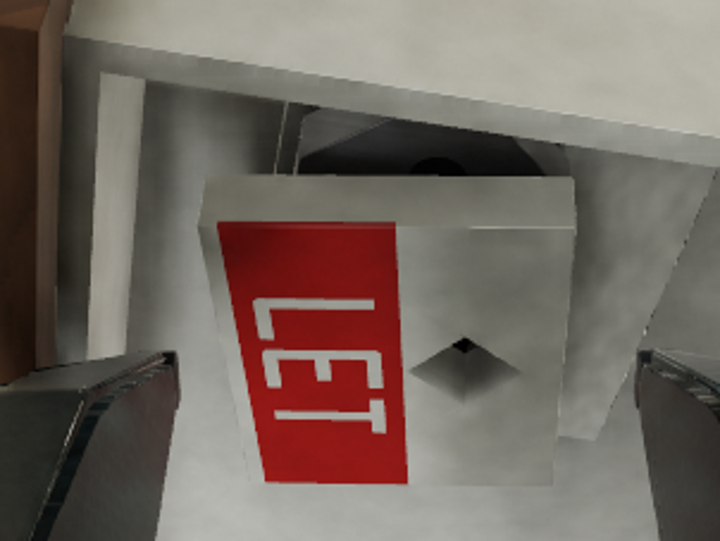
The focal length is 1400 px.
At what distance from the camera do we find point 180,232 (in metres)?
0.16

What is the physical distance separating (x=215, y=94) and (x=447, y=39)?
1.64 inches

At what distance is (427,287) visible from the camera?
0.456 feet

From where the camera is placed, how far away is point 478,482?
166 mm

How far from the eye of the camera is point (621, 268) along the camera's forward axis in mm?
157

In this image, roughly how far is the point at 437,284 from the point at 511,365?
16mm

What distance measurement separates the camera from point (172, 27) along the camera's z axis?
107 millimetres

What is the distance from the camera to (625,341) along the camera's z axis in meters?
0.17

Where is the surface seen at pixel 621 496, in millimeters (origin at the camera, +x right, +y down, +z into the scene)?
(36, 31, 194)

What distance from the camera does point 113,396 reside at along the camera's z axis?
106 mm

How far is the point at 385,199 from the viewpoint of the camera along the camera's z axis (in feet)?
0.44

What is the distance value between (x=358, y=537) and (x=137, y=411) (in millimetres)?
94

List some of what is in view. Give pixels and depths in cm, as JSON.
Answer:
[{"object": "lettered rectangular block", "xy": [311, 403], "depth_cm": 15.6}]

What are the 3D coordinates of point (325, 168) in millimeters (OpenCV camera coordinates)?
(-3, -10, 140)
